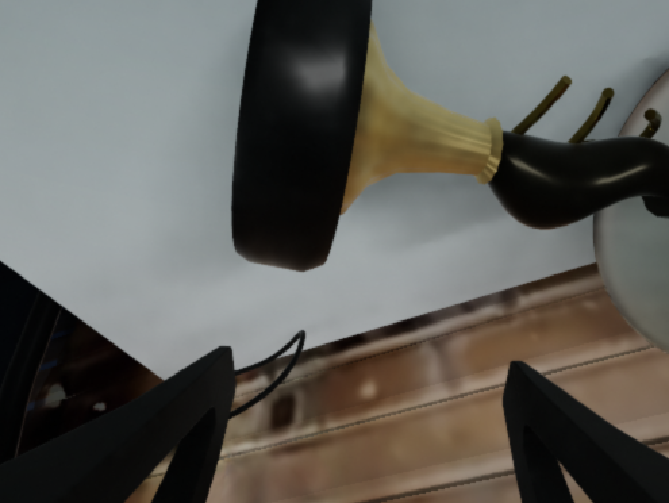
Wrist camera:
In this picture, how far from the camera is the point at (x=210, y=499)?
390 mm
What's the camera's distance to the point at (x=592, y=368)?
314 mm
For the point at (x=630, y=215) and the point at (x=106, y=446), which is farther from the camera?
the point at (x=630, y=215)
